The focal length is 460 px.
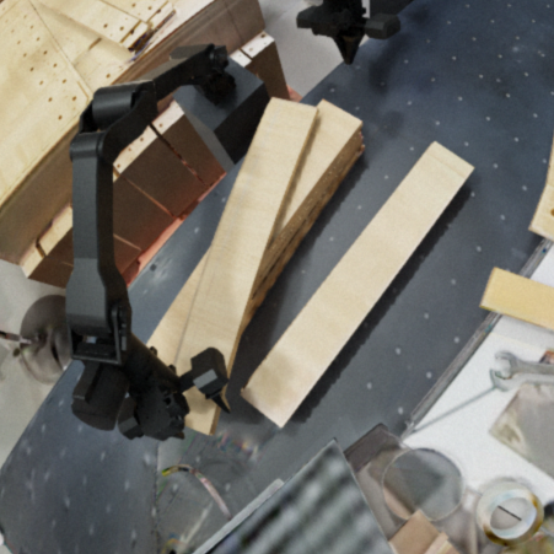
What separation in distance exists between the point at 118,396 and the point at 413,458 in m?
0.440

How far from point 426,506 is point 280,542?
24.8cm

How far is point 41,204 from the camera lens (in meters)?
1.300

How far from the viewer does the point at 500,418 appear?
25.08 inches

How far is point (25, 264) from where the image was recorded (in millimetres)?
1403

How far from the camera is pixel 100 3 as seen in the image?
1.135 metres

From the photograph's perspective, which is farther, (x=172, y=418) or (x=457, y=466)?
(x=457, y=466)

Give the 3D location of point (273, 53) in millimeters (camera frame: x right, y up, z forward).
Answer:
(-44, 744, 1421)

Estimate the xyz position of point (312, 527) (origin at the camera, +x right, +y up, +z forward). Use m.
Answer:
(0.027, -0.326, 0.539)

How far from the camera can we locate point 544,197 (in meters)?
0.665

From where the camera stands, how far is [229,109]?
33.32 inches

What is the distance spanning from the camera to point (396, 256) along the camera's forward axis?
752 mm

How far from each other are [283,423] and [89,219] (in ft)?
1.475

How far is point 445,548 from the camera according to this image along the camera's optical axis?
60.8cm

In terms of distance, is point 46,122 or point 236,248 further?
point 46,122

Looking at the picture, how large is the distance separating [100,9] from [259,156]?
0.851 meters

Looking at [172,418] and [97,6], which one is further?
[97,6]

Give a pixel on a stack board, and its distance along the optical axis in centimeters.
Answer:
[284, 149], 74.7 centimeters
